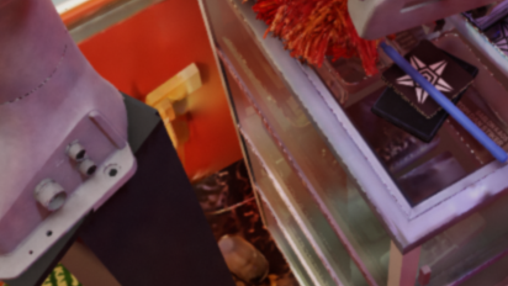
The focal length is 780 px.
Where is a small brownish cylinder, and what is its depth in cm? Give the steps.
Pixel: (243, 263)
Edges: (222, 237), (263, 279)
Size in the image = √((263 - 222)² + (279 - 237)²) = 59 px
Physical size ≈ 12.9 cm
Distance from the camera = focal length × physical size / size in the image = 780 × 12.9 / 59 = 170.5 cm
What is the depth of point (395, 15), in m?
0.593
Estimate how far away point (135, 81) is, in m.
1.470
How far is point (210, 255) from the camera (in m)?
1.084
